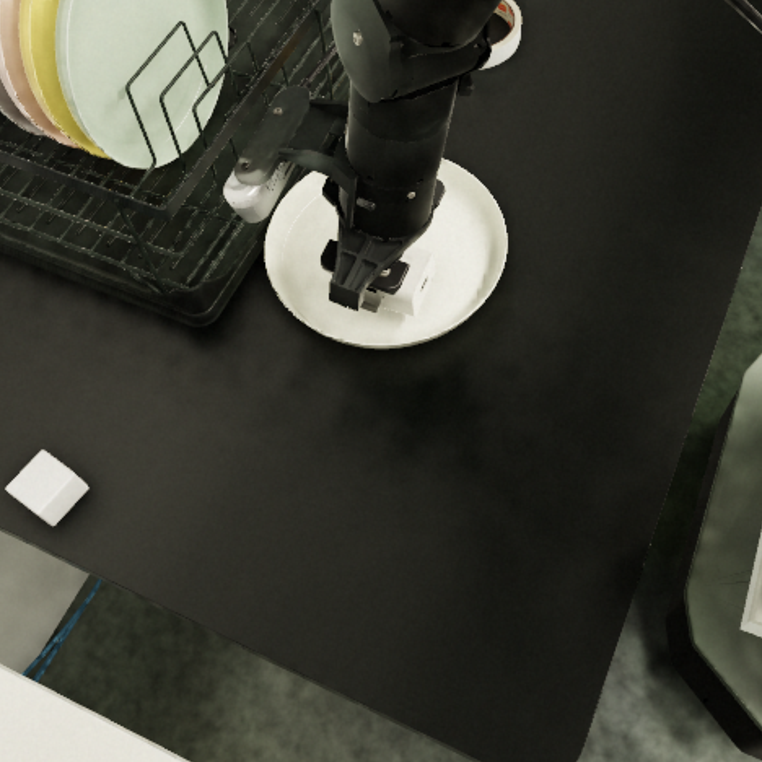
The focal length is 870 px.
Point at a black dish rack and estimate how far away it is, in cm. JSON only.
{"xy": [303, 26], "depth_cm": 62.8}
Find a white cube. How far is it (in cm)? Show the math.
Position in the image: (44, 499)
Opposite edges: (24, 467), (69, 508)
Span in pixels = sqrt((69 - 24)**2 + (508 - 467)**2) = 61 px
Real span ~ 4.0 cm
Distance = focal length * real span / span in pixels = 870 * 4.0 / 61 = 57.0 cm
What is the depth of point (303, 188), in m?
0.695
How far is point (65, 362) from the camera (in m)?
0.641
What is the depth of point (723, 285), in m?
0.655
